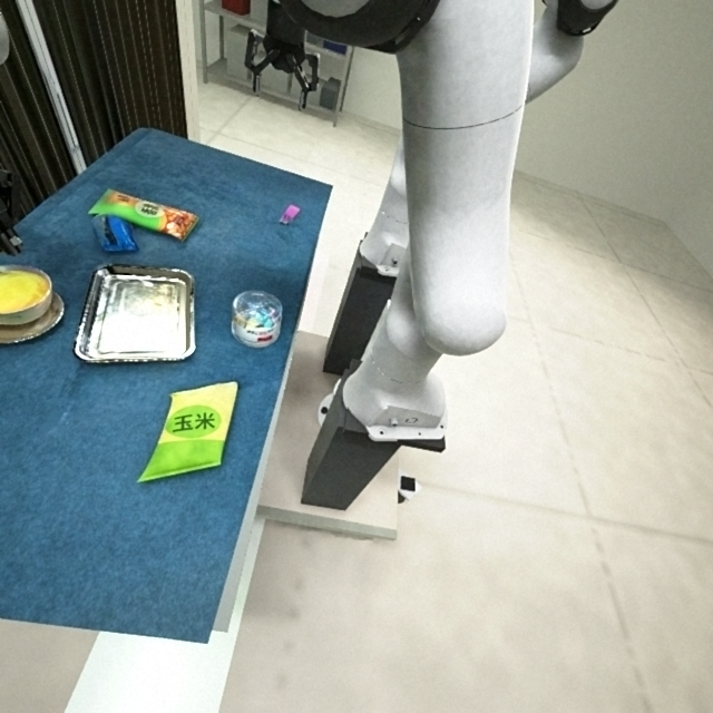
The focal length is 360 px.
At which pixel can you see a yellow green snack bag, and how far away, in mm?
(193, 419), 590 mm

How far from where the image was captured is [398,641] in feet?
3.63

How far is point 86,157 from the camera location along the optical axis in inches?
46.95

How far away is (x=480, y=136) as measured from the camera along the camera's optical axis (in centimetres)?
30.7

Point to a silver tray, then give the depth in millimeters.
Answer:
[124,309], 721 millimeters

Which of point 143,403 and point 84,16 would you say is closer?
point 143,403

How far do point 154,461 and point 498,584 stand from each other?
128.2 centimetres

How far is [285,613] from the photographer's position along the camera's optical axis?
3.531 feet

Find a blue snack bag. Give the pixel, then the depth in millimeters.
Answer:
[120,233], 809 millimeters

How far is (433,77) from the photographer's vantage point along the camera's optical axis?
28.4cm

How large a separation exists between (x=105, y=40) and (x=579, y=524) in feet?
7.98

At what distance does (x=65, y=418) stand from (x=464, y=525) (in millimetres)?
1319

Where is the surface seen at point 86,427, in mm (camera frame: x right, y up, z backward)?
(-429, -112, -571)

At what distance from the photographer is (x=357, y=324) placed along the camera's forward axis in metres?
1.19

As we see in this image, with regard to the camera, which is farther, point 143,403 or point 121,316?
point 121,316

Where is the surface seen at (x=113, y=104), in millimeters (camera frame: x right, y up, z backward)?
(-816, 846, -1204)

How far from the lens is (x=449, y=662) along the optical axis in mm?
1109

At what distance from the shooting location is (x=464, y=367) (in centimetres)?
191.0

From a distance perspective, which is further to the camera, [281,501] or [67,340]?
[281,501]

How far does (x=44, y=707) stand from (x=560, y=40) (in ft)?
5.85

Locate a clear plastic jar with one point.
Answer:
[264, 312]
